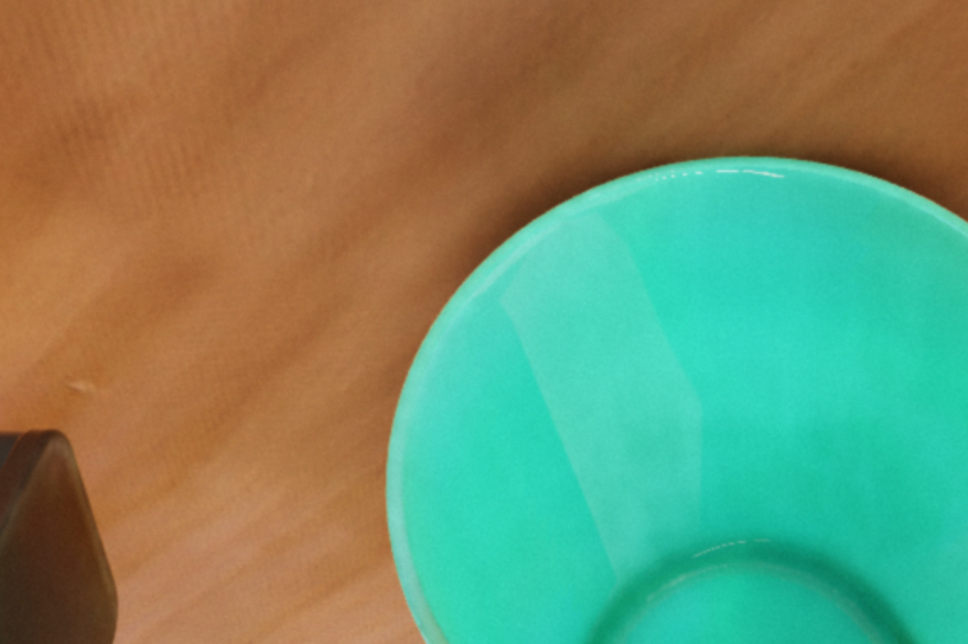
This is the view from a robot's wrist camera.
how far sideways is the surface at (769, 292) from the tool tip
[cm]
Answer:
1.4 right
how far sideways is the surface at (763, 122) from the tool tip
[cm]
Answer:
1.2 right
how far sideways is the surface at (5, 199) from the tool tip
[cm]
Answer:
4.9 left
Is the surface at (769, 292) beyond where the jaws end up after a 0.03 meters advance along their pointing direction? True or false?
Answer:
False.
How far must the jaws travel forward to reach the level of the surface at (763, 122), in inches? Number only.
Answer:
0.4
